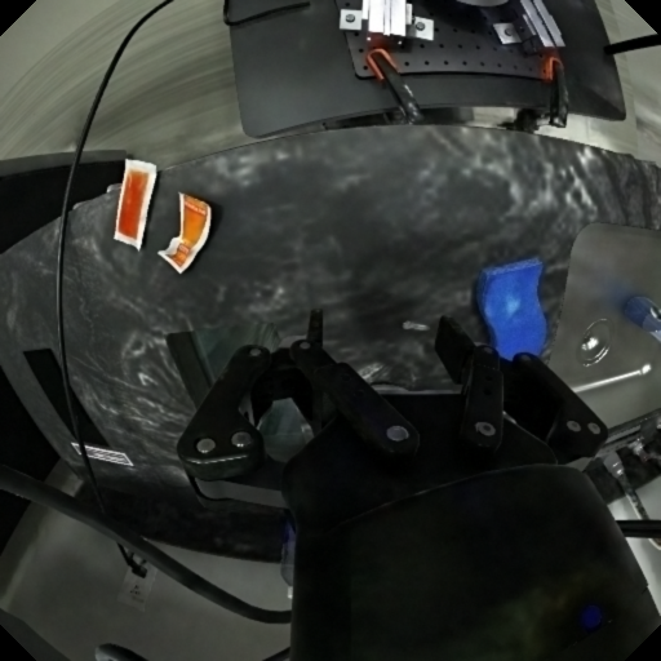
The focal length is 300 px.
[request] is the blue sponge at 522,327 more distant from the lens than the dish soap bottle at 637,310
Write 1 for yes and 0 for no.
[reply] 0
[request] Range to the ketchup packet at 133,220? Give it in centimeters.
[reply] About 25.6 cm.
[request] does the orange packet at 187,243 sit further than 60 cm away from the lens
Write 1 for yes and 0 for no.
[reply] 0
[request] If I'm looking through this camera, how far away is the surface at 264,333? Give it in centimeters.
[reply] Looks like 70.9 cm.
[request] whats closer to the camera the surface at 431,189 or the surface at 421,318
[reply] The surface at 431,189, by the look of it.
[request] Checking: how far is the surface at 433,100 from my camera right now? Give it in centimeters.
[reply] That's 28.8 cm.
